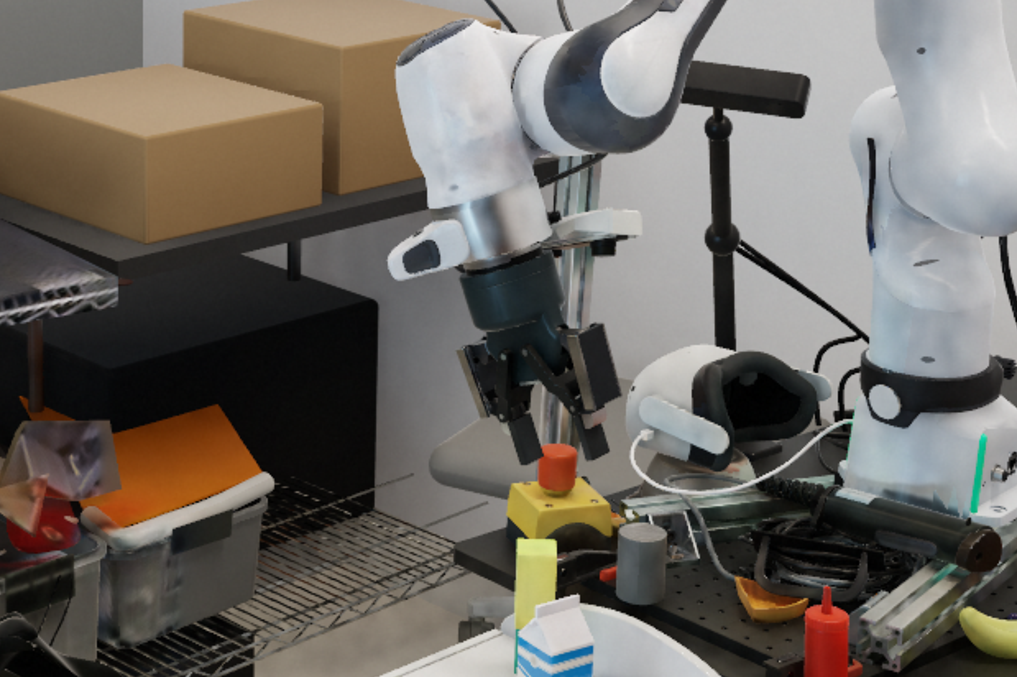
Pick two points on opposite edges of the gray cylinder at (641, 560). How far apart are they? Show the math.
Physical span: about 7.3 cm
Opposite edges: (639, 604), (643, 522)
Apparent span = sqrt((643 - 639)^2 + (604 - 522)^2) = 82 px
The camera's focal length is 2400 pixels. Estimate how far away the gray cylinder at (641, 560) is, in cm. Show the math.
Depth = focal length * physical span / apparent span = 2400 * 7.3 / 82 = 213.7 cm
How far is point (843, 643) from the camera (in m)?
1.953
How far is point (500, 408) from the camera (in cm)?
191.4
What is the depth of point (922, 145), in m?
2.125
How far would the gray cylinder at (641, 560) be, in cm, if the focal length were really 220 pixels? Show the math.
Depth = focal length * physical span / apparent span = 220 * 7.3 / 82 = 19.6 cm
